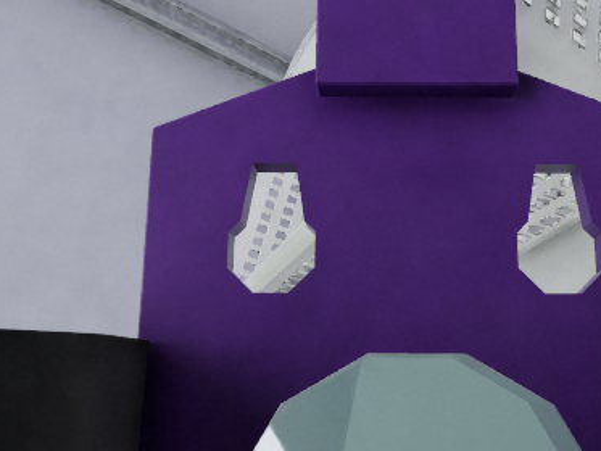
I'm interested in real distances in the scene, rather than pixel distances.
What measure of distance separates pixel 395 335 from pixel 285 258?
0.954 ft

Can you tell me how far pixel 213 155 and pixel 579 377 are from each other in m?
0.050

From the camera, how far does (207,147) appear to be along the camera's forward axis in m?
0.093

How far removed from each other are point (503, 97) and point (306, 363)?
4.0 cm

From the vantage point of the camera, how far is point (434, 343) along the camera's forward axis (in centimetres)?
8.5

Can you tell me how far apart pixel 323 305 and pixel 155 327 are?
0.063 ft

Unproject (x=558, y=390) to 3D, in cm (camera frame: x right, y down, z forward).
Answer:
(2.9, 1.9, 8.3)

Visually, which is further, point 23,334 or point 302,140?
point 302,140

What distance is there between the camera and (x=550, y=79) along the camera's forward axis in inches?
10.59

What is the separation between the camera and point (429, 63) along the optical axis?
8.8 cm

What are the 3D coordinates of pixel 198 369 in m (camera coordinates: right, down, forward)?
(-0.011, 0.016, 0.087)

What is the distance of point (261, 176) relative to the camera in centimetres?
57.8

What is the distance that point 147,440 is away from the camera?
86 millimetres

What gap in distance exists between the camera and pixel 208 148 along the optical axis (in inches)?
3.64

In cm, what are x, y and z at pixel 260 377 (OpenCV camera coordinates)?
(-0.4, 1.7, 8.6)

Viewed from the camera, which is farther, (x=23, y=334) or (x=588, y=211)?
(x=588, y=211)

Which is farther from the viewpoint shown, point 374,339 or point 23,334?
point 374,339

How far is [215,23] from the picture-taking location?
68.5cm

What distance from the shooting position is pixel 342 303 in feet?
0.286
